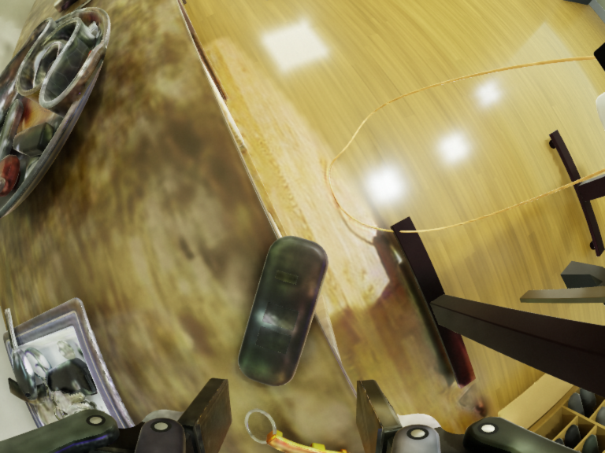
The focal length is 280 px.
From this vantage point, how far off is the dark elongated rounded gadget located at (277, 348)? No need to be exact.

around 15 cm

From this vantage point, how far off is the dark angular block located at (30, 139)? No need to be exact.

around 17 cm

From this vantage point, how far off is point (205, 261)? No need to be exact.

around 17 cm

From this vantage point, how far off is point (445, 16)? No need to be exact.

around 105 cm

